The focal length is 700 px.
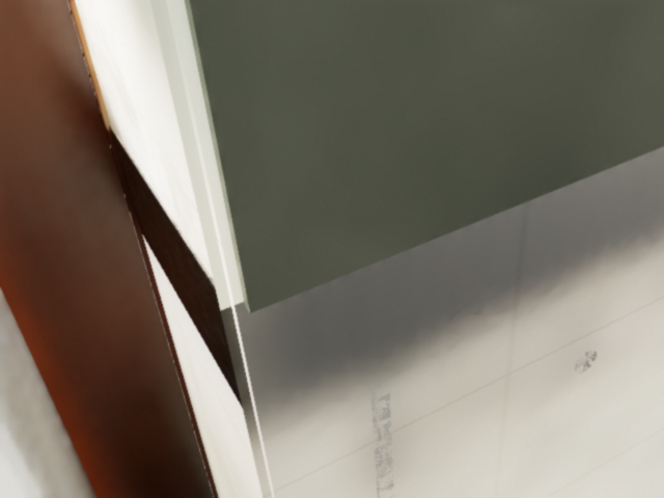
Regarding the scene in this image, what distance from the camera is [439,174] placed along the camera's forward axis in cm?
63.3

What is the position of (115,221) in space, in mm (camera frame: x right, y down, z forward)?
(-307, -39, 1000)

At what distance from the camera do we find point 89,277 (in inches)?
40.37

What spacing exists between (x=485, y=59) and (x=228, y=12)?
0.233 meters

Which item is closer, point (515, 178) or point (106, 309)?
point (515, 178)

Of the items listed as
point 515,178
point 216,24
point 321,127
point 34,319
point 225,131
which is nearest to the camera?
point 216,24

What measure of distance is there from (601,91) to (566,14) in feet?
0.345

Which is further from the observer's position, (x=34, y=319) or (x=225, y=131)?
(x=34, y=319)

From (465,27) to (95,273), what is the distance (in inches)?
26.78

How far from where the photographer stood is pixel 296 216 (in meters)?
0.578

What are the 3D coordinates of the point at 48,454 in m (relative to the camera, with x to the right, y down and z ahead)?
(-0.318, 0.231, 0.790)

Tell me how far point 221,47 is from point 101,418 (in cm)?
86.6

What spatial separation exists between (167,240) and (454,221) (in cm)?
32.5

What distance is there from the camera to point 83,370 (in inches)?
43.42

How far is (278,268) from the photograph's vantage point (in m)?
0.597

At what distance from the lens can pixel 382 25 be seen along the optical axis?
1.727 ft

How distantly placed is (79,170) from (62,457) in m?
0.381

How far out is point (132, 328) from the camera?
3.631 ft

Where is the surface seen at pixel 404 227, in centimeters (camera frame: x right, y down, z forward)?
(6.6, -1.9, 64.5)

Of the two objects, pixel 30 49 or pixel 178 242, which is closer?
pixel 178 242

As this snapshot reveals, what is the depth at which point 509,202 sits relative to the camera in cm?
69.9

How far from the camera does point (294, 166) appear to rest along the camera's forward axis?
55.2cm

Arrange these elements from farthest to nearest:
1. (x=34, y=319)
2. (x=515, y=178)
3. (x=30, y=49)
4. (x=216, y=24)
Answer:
(x=34, y=319), (x=30, y=49), (x=515, y=178), (x=216, y=24)
